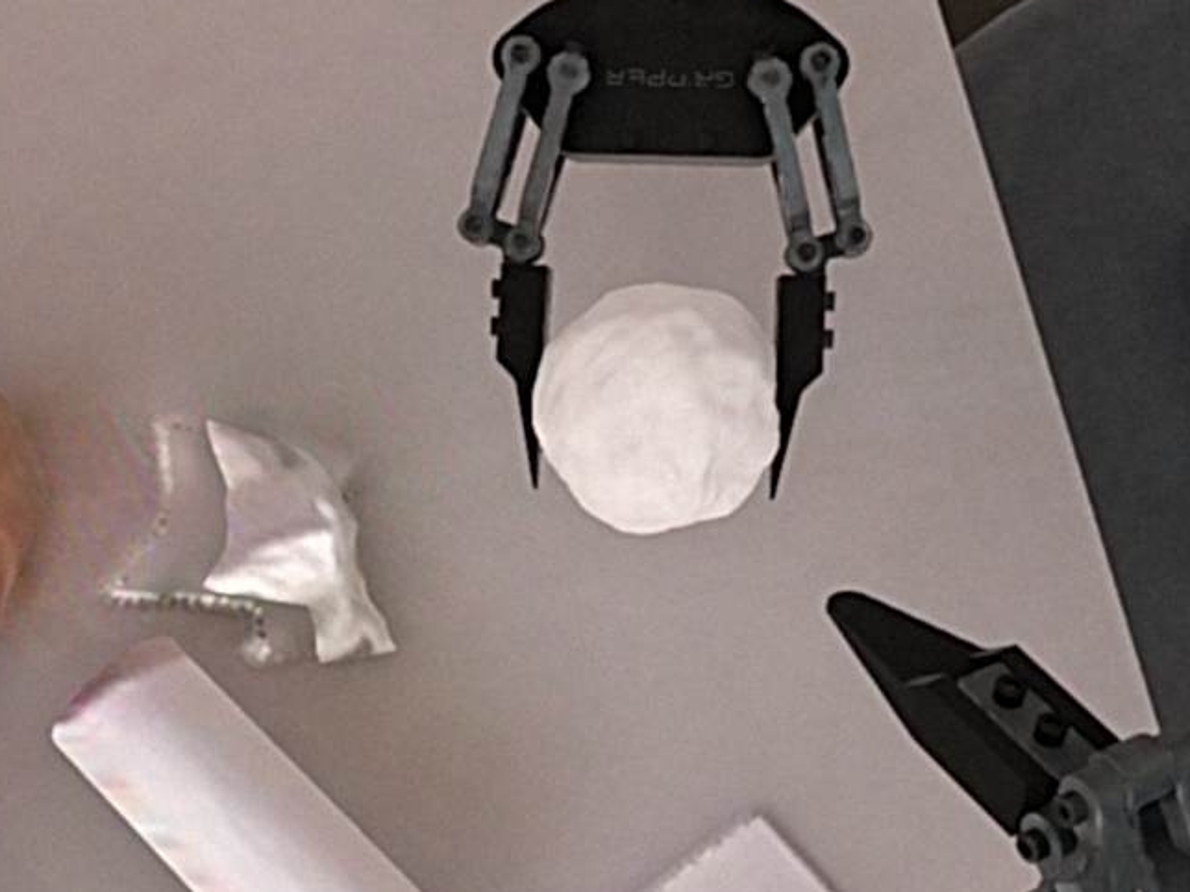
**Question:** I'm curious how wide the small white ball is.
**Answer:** 63 mm

